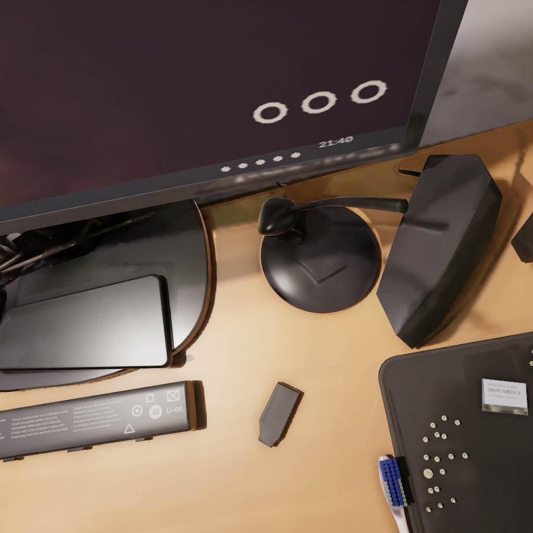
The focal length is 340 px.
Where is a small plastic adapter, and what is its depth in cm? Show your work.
Position in the image: (270, 419)
Endpoints: (262, 442), (290, 386)
Apparent size = sqrt((290 - 262)^2 + (442 - 386)^2) = 63 px
True size ≈ 4.7 cm
Distance from the camera = focal length * true size / apparent size = 340 * 4.7 / 63 = 25.4 cm
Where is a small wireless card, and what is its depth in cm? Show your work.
Position in the image: (500, 392)
Endpoints: (503, 412), (506, 381)
Apparent size = sqrt((506 - 503)^2 + (412 - 381)^2) = 31 px
True size ≈ 2.3 cm
Distance from the camera = focal length * true size / apparent size = 340 * 2.3 / 31 = 25.2 cm
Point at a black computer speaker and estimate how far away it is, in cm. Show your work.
Position in the image: (434, 275)
Endpoints: (400, 339), (478, 155)
Apparent size = sqrt((478 - 400)^2 + (339 - 155)^2) = 200 px
True size ≈ 14.2 cm
Distance from the camera = focal length * true size / apparent size = 340 * 14.2 / 200 = 24.1 cm
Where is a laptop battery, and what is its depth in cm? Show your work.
Position in the image: (145, 412)
Endpoints: (92, 395), (100, 444)
Apparent size = sqrt((100 - 92)^2 + (444 - 395)^2) = 50 px
True size ≈ 3.8 cm
Distance from the camera = focal length * true size / apparent size = 340 * 3.8 / 50 = 25.8 cm
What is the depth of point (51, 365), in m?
0.292
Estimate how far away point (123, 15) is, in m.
0.140
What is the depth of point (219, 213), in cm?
33.9
